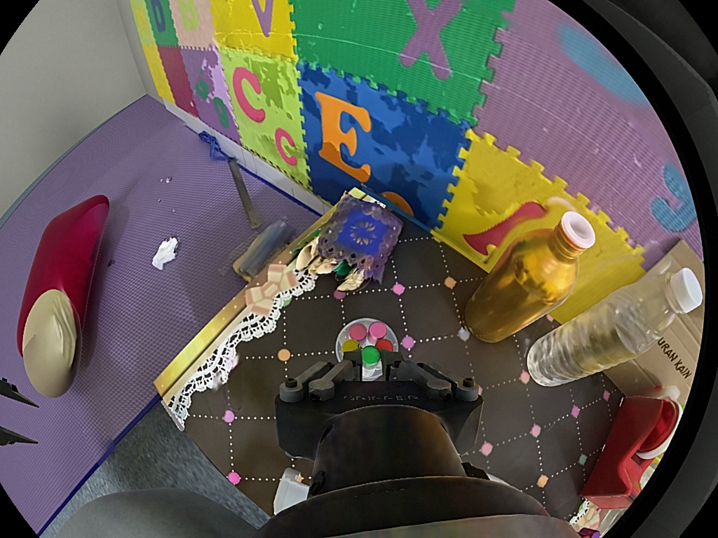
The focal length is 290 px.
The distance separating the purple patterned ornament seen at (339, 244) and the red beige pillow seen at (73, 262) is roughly 82.3 cm.
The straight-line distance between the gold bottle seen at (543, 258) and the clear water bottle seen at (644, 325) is 10.7 cm.
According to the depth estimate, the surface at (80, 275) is 54.5 cm from the camera.
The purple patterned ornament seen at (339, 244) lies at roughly 35.3 cm from the camera.
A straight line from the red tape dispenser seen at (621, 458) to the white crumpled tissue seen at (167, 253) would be 99.4 cm long.
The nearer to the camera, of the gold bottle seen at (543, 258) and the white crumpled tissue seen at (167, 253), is the gold bottle.
